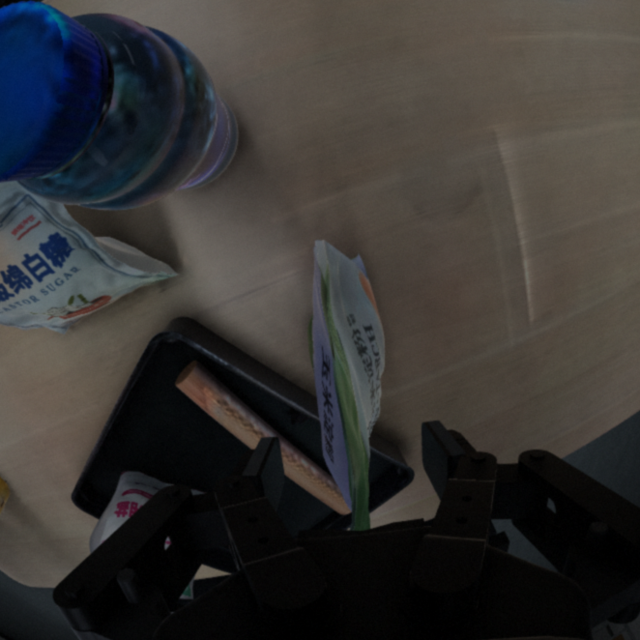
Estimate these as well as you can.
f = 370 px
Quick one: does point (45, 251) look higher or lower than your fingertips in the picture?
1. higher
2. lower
1
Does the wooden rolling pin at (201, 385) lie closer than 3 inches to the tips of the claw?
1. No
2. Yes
1
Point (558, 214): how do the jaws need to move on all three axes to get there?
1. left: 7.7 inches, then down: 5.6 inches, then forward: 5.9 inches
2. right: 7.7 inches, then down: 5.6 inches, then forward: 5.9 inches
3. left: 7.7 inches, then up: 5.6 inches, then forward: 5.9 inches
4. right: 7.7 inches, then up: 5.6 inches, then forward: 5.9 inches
4
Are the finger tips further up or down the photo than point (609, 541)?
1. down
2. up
2
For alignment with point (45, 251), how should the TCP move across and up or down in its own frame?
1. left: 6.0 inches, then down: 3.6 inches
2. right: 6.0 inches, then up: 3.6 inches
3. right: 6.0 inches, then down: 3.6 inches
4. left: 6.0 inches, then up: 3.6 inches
4
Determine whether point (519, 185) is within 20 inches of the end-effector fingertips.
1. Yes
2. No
1
